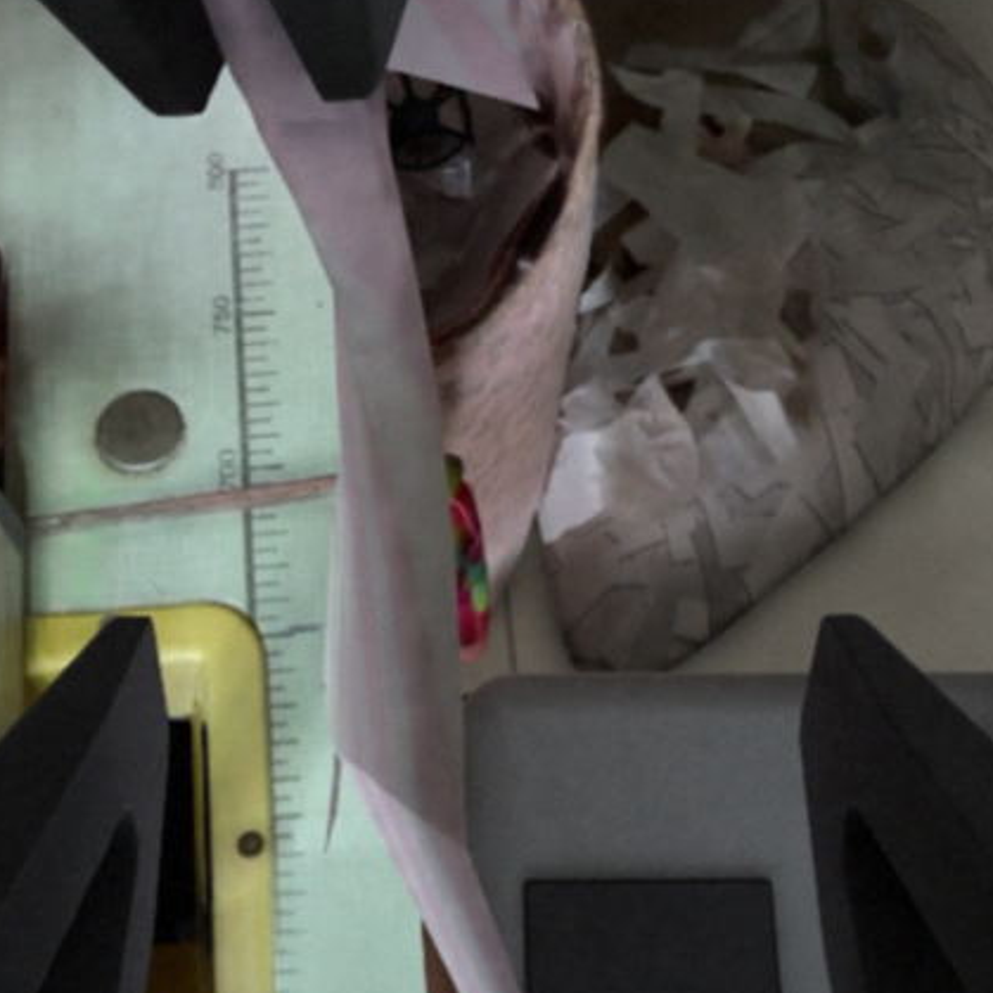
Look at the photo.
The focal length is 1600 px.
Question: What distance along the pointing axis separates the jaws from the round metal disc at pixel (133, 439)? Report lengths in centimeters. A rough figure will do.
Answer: approximately 27 cm

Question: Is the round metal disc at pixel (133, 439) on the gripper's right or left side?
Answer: left

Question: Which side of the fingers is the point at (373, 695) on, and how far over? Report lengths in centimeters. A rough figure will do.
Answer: 1 cm to the left

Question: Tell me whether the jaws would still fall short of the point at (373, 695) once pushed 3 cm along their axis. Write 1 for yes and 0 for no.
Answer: 0

